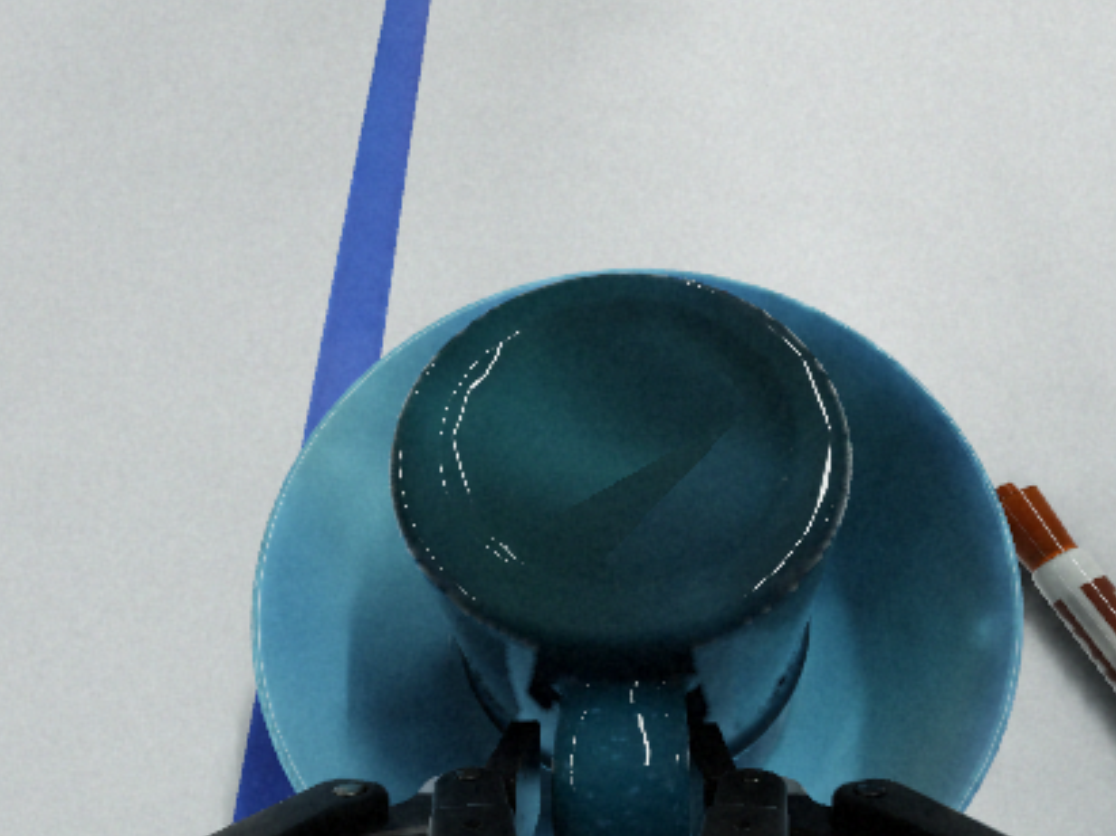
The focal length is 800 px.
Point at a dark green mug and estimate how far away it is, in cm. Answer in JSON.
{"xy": [674, 522], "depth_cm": 15.2}
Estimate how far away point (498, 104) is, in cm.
37.7
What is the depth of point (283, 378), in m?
0.29
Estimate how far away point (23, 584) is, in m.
0.25
